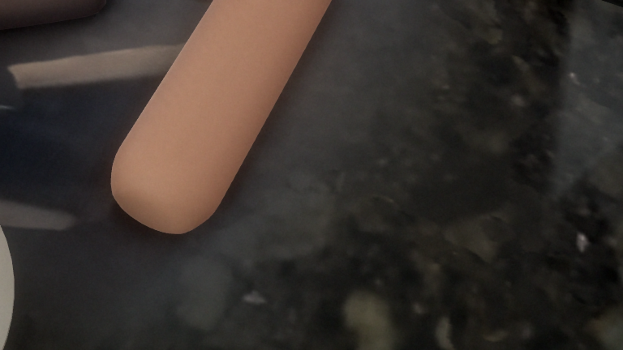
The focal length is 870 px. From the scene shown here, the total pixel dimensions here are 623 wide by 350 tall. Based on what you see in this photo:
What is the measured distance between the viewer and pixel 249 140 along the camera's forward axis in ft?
1.073

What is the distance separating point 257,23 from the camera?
0.332m

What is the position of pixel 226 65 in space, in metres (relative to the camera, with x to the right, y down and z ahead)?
(-0.031, -0.040, 0.321)

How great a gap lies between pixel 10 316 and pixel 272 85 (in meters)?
0.131

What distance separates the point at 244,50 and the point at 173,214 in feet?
0.222

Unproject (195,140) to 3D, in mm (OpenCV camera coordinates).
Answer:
(-41, -12, 307)

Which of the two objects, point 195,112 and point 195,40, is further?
point 195,40

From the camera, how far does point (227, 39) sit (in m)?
0.327

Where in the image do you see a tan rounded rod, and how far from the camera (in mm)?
[188,113], 311 mm

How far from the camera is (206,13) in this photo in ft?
1.127

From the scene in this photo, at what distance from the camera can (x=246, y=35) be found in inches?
12.93

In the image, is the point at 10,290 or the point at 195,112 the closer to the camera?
the point at 10,290

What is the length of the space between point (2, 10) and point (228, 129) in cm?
10.5

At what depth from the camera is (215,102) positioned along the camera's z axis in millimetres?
315

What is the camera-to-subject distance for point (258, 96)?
1.072 feet

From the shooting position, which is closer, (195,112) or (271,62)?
(195,112)

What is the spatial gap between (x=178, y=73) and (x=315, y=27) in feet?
0.216

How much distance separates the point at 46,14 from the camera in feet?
1.152
